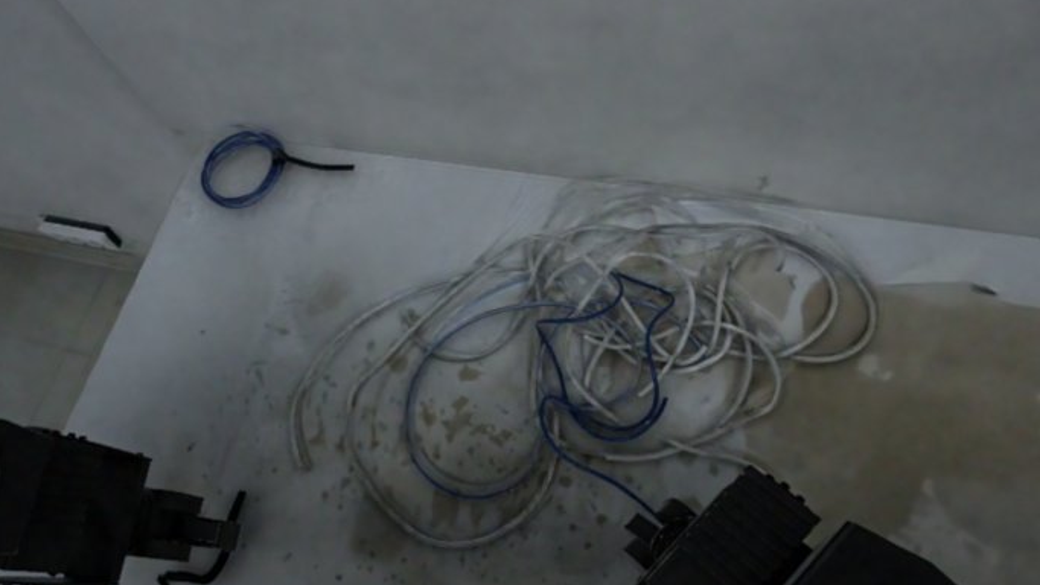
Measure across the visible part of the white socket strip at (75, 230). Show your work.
Actual span ~ 21.3 cm
Edge pixels: (41, 224), (129, 241)
Span in the image = sqrt((129 - 41)**2 + (241 - 224)**2) = 90 px
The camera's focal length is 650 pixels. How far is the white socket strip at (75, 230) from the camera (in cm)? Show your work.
Distance = focal length * actual span / span in the image = 650 * 21.3 / 90 = 153.8 cm
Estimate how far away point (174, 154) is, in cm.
107.9
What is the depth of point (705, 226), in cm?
70.0
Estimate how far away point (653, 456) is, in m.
0.626
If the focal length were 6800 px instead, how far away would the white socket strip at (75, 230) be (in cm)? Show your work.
Distance = focal length * actual span / span in the image = 6800 * 21.3 / 90 = 1609.3 cm
